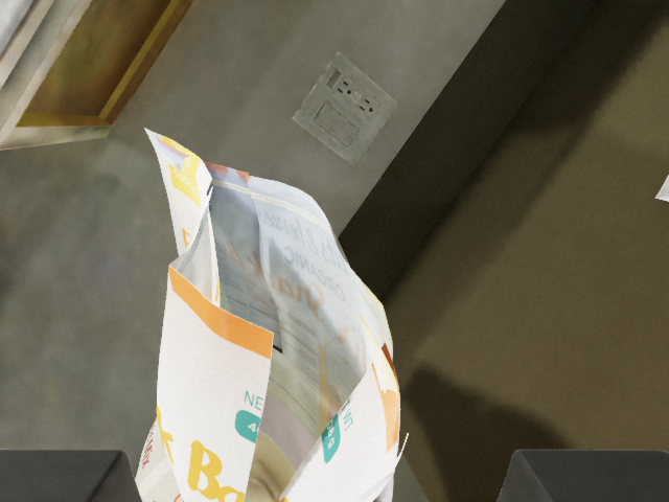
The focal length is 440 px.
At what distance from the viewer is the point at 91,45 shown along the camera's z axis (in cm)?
37.6

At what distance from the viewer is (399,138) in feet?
2.11

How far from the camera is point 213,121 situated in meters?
0.58

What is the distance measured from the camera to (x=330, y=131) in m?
0.61

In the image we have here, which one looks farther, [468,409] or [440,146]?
[440,146]

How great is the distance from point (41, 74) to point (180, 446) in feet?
0.84

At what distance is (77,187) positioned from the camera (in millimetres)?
561

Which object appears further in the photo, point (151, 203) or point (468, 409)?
point (151, 203)

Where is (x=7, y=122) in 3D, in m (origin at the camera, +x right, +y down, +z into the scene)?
(-0.203, -0.080, 0.275)

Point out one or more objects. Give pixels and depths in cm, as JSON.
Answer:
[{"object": "big packet", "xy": [320, 412], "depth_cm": 28.0}]

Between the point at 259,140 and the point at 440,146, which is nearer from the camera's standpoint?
the point at 259,140

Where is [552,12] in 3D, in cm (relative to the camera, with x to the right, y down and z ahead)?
(30.9, -33.8, 62.4)

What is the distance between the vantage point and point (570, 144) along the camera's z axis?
0.51 m

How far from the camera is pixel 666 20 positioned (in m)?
0.49

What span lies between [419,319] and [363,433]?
46.1 centimetres

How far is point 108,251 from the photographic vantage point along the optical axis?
1.936 ft

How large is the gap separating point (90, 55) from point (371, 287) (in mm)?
449

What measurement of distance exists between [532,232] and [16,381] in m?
0.70
